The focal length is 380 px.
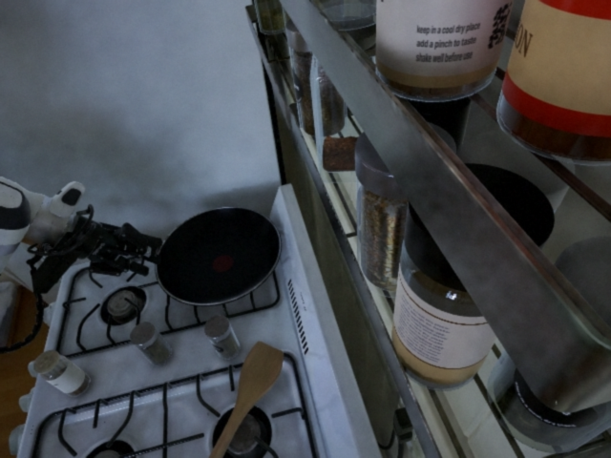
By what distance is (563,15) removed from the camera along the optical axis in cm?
8.4

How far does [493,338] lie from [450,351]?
17 millimetres

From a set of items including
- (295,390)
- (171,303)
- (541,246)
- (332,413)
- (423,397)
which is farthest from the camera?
(171,303)

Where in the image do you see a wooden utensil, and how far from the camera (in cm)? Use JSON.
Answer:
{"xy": [268, 364], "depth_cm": 67.1}

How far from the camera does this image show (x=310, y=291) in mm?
690

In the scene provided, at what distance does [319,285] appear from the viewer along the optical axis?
695 mm

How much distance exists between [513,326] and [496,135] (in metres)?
0.117

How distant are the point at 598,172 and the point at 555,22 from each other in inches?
3.44

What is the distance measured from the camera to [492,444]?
0.302 meters

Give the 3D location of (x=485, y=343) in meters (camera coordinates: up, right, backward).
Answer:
(-0.045, 0.071, -0.150)

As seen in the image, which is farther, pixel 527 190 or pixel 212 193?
pixel 212 193

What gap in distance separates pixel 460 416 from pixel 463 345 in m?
0.257

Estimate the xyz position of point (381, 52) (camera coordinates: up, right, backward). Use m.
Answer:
(0.061, 0.026, -0.131)

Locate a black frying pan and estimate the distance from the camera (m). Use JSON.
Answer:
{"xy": [221, 242], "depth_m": 0.885}

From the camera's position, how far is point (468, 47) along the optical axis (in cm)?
11.6

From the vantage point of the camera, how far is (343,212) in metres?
0.566

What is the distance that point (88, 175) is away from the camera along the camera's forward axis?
2.792 feet

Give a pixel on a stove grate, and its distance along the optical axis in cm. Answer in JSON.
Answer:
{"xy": [114, 343], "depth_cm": 76.4}

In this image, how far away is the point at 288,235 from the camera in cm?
81.1

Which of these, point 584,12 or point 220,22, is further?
point 220,22
